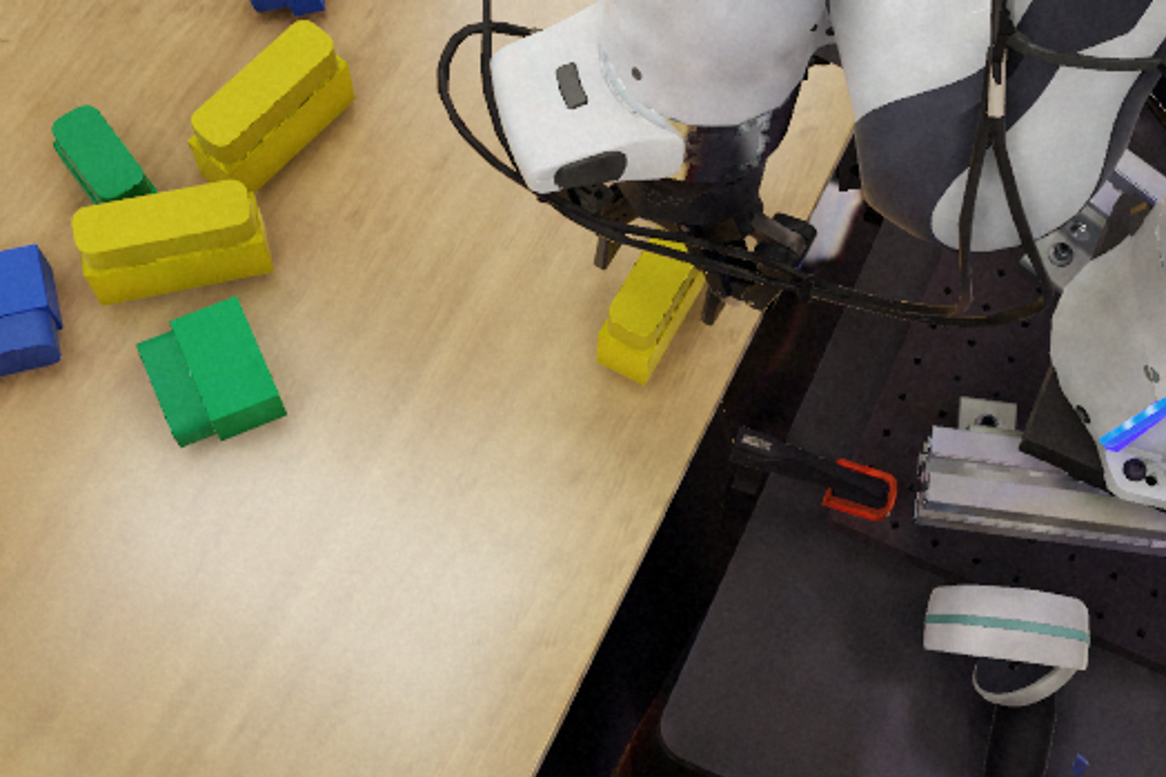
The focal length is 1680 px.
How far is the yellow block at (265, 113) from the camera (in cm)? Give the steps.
Physical size ≈ 10.5 cm
Endpoints: (200, 174), (335, 50)
Apparent size = √((335 − 200)² + (174 − 50)²) = 183 px
Depth = focal length × physical size / apparent size = 1680 × 10.5 / 183 = 96.4 cm
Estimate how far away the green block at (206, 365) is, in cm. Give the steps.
Physical size ≈ 7.0 cm
Endpoints: (185, 313), (234, 435)
Apparent size = √((234 − 185)² + (435 − 313)²) = 131 px
Depth = focal length × physical size / apparent size = 1680 × 7.0 / 131 = 89.8 cm
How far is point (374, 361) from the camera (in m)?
0.934
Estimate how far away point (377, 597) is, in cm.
88.9
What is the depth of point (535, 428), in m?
0.929
